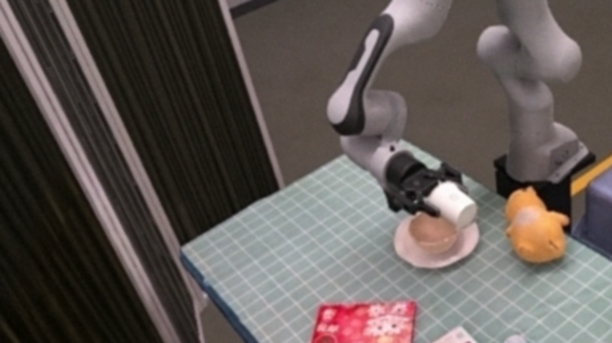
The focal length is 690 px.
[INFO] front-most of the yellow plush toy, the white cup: the white cup
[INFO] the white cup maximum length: 0.10m
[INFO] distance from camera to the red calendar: 1.46m
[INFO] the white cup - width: 0.06m
